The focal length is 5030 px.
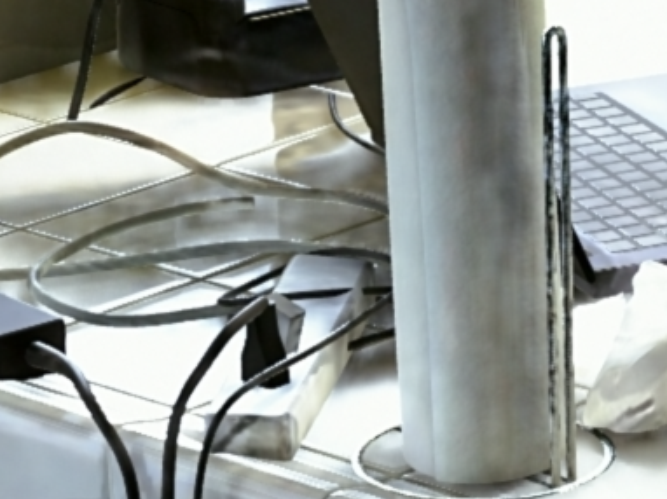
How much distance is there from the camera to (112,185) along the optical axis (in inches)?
117.46

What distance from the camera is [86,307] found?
2.77 meters

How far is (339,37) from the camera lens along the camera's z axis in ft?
9.71

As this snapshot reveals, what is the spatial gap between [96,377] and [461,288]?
28.8 centimetres

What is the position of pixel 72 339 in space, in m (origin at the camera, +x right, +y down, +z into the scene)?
(-0.141, 0.049, 2.718)

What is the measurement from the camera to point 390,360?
2662 mm

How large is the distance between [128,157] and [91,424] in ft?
1.58

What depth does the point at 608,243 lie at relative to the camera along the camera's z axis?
2.78 metres

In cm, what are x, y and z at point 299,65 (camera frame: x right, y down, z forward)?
(-2.1, -11.5, 315.0)

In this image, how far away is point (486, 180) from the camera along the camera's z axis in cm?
242.8

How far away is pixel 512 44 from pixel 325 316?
28.6cm

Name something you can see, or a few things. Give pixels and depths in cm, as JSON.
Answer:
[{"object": "white paper towel roll", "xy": [481, 129], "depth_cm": 242.1}]

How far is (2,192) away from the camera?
9.777 ft

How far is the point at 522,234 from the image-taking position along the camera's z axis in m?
2.44

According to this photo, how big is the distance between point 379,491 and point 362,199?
43.7 cm
